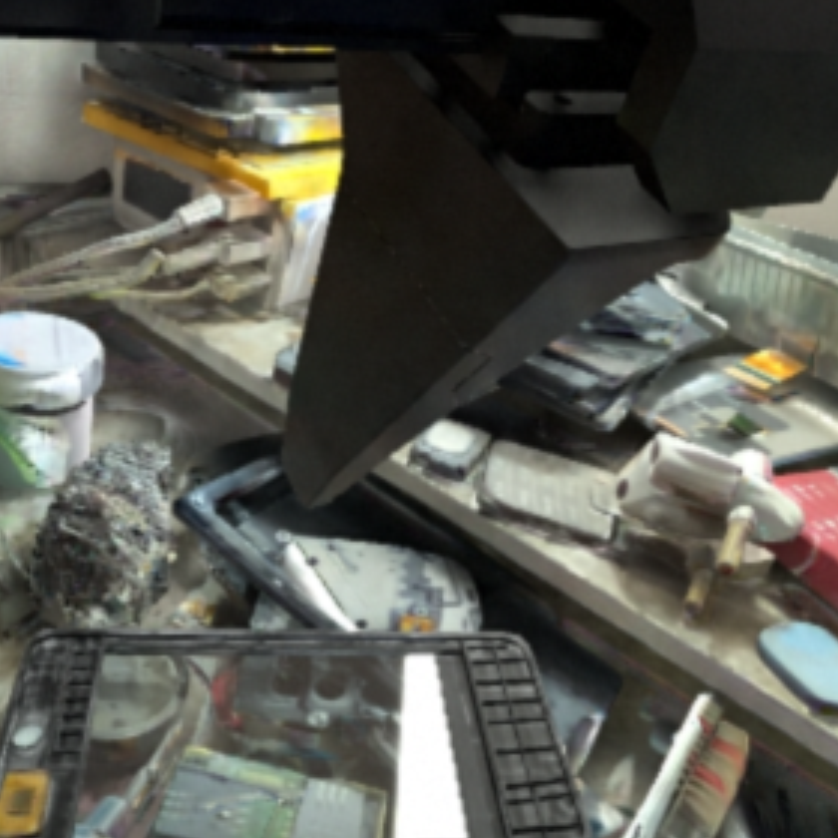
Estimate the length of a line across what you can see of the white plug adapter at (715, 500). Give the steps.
Real span ≈ 4.1 cm
Edges: (648, 550), (769, 461)
Span in the image = √((769 - 648)² + (550 - 461)²) = 150 px
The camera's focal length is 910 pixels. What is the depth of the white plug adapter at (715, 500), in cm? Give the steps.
Distance from the camera = focal length · real span / span in the image = 910 · 4.1 / 150 = 24.9 cm
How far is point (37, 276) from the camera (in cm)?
29.6
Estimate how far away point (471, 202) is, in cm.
10.7
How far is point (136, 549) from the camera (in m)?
0.239
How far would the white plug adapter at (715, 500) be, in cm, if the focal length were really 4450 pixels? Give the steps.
Distance from the camera = focal length · real span / span in the image = 4450 · 4.1 / 150 = 121.6 cm
